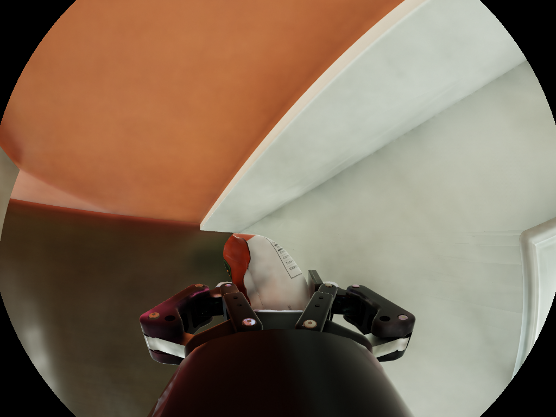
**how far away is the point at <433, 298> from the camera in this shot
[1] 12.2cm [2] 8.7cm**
[1] 12.2cm

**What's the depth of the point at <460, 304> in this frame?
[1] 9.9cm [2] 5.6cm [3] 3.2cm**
[1] 9.9cm

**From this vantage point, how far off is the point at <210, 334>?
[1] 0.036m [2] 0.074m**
[2] 0.074m

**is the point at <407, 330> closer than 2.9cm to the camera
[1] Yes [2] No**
[2] No

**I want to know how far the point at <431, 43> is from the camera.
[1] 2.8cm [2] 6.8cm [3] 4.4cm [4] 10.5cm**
[2] 6.8cm

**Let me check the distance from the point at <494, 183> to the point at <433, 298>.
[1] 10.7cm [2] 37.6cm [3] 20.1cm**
[1] 10.7cm

